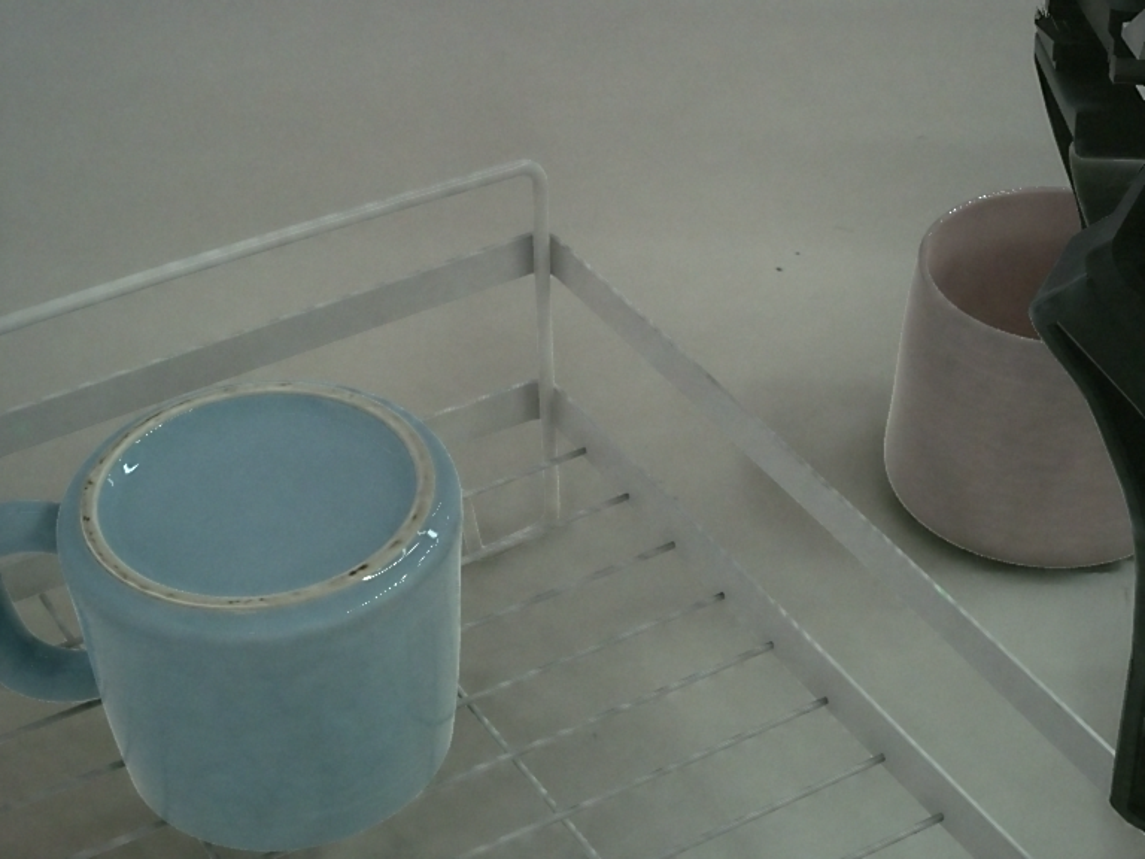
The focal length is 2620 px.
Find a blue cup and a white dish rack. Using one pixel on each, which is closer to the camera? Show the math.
Blue cup: pixel (289, 665), depth ~ 64.0 cm
White dish rack: pixel (819, 674), depth ~ 73.2 cm
Compare the depths: 64.0 < 73.2
Closer: blue cup
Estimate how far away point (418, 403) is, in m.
0.922
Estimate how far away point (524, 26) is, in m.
1.129
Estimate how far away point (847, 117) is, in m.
1.064
